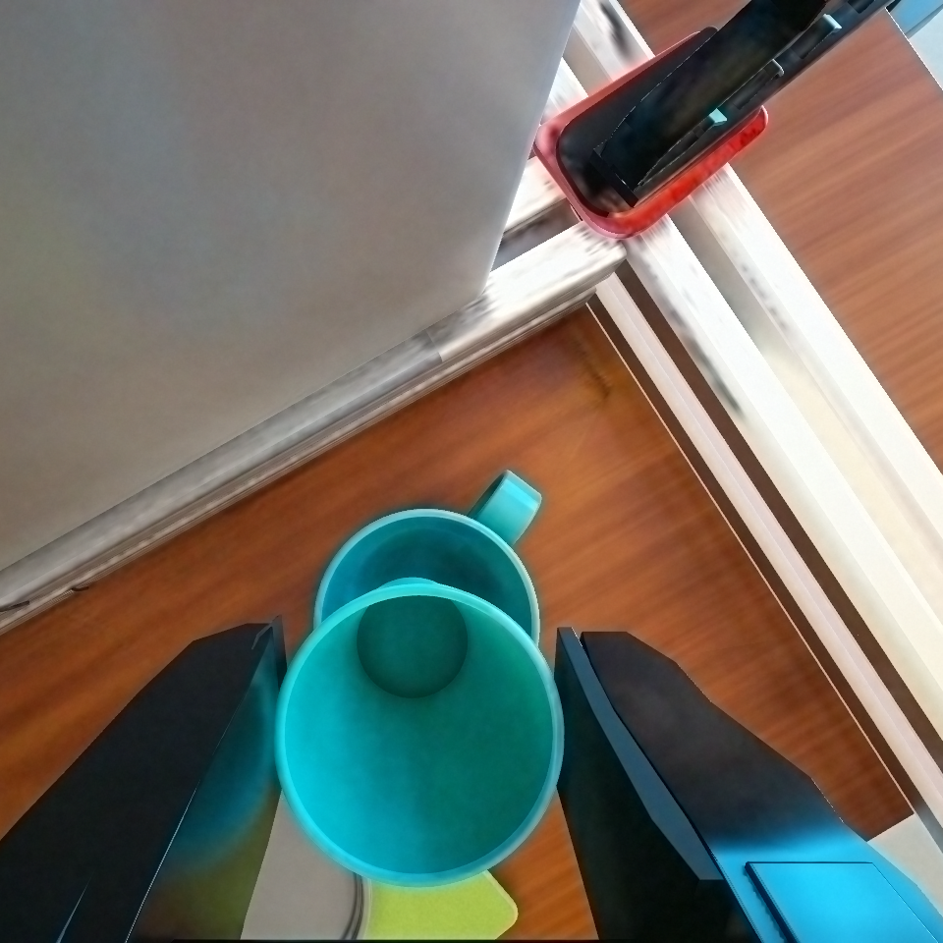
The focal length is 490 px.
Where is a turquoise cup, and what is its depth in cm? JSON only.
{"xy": [424, 701], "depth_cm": 11.6}
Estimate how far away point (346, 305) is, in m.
0.096
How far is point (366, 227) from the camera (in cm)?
7.6
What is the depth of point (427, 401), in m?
0.176
